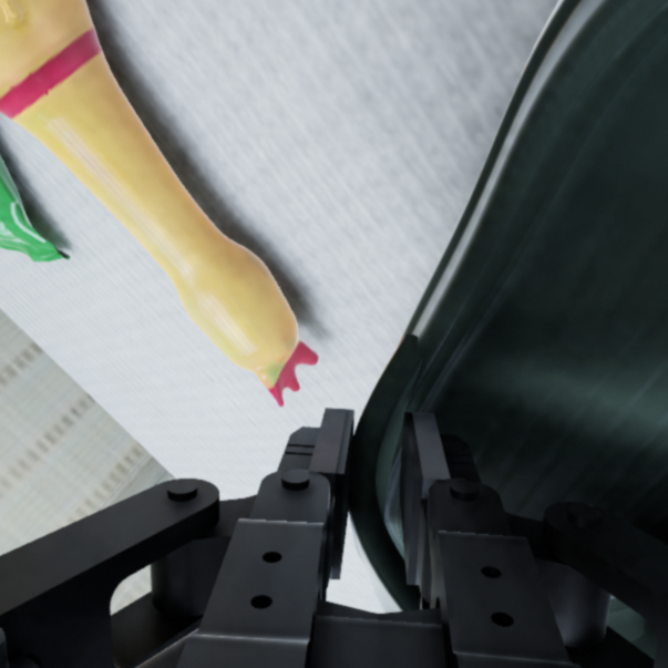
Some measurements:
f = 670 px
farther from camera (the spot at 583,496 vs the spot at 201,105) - The spot at 201,105.
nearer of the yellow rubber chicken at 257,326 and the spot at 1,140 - The yellow rubber chicken at 257,326.
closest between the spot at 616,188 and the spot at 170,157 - The spot at 616,188.
